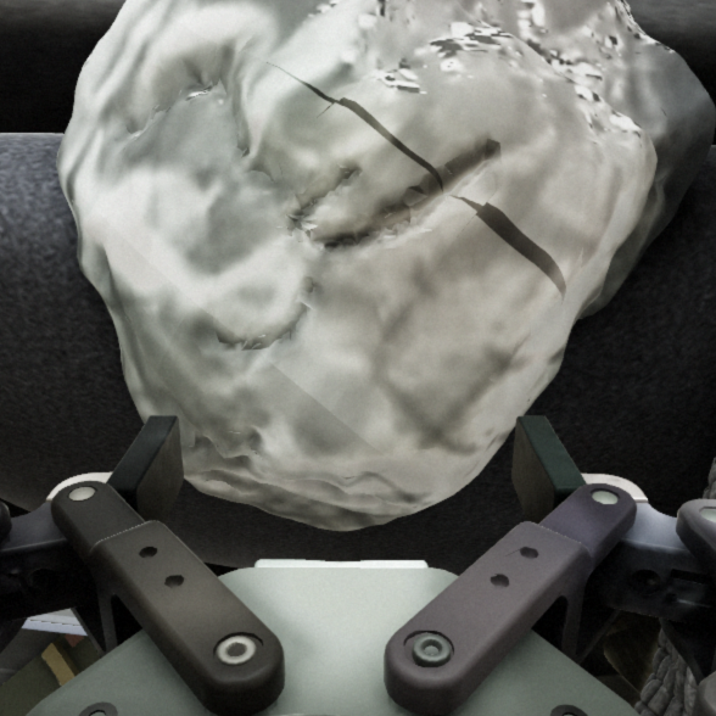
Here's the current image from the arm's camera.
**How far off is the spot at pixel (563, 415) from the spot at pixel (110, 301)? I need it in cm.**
It comes to 19cm.

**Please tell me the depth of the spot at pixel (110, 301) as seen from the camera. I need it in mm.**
Somewhere near 263mm.

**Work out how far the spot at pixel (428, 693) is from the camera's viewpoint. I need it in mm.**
Somewhere near 88mm.

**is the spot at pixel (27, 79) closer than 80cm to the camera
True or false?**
true

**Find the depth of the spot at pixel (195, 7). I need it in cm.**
25cm.

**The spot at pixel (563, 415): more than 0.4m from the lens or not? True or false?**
false

